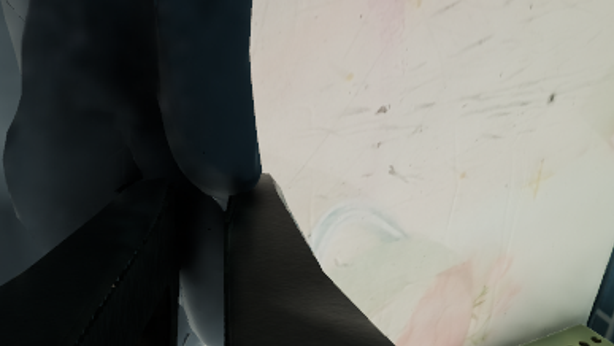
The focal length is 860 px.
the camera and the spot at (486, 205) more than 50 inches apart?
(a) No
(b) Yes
a

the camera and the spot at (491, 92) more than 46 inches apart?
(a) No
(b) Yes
a

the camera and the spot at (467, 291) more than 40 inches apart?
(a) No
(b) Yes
a

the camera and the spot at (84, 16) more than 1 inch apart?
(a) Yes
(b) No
a

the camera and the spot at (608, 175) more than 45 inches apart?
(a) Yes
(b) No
b

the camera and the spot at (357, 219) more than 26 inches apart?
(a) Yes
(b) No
b

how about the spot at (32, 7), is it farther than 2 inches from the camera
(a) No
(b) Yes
b

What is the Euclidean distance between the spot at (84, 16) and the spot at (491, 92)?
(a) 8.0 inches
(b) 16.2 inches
b

